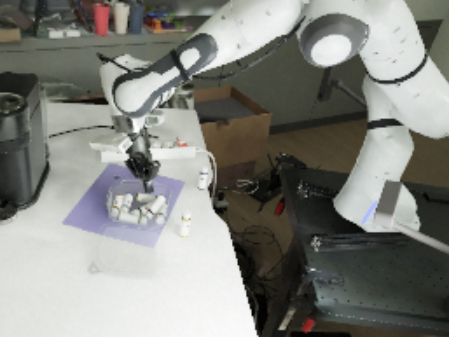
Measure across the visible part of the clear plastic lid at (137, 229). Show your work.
Real size ~ 15.8 cm
Edge pixels: (103, 224), (164, 233)
Size in the image = sqrt((164 - 103)**2 + (233 - 224)**2) = 62 px
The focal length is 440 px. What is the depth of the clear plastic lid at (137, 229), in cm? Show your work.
Distance from the camera = focal length * real size / size in the image = 440 * 15.8 / 62 = 112.1 cm
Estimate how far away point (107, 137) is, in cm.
106.7
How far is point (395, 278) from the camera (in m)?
1.08
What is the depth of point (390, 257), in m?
1.14
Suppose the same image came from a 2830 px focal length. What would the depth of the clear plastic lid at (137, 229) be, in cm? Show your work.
Distance from the camera = focal length * real size / size in the image = 2830 * 15.8 / 62 = 721.2 cm
